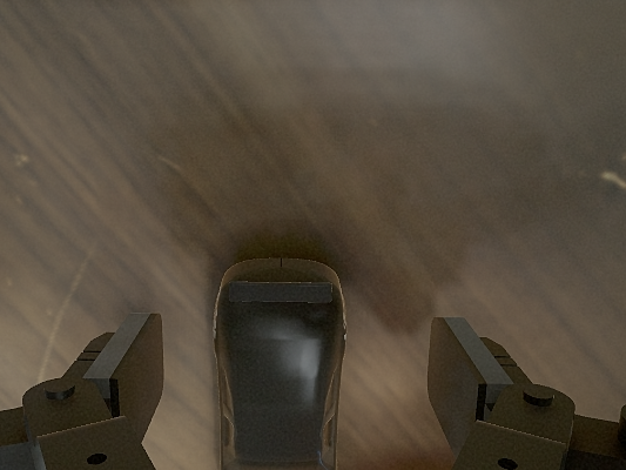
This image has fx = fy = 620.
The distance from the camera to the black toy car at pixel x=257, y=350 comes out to 0.148 m.
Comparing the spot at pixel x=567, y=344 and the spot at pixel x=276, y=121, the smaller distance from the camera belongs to the spot at pixel x=276, y=121.
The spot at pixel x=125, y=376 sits 0.117 m from the camera.
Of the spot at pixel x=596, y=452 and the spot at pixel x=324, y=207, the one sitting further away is the spot at pixel x=324, y=207.
